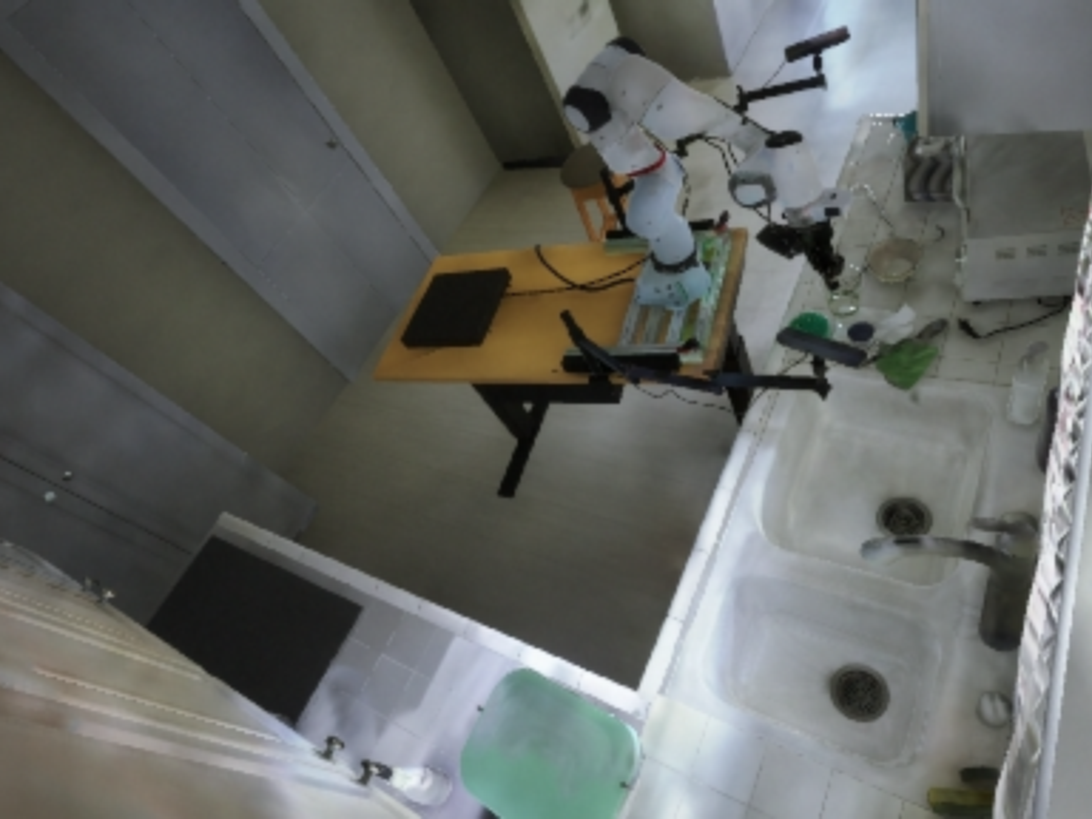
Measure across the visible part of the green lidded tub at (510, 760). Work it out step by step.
True span ≈ 31.5 cm
Edge pixels: (474, 723), (633, 802)
Apparent span = √((633 - 474)² + (802 - 723)²) = 178 px
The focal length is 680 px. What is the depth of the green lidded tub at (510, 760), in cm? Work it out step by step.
Depth = focal length × true span / apparent span = 680 × 31.5 / 178 = 120.3 cm
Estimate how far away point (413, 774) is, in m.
1.304
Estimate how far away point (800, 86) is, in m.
2.013
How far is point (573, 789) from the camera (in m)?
1.068
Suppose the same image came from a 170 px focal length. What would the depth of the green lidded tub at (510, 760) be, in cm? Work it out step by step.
Depth = focal length × true span / apparent span = 170 × 31.5 / 178 = 30.1 cm
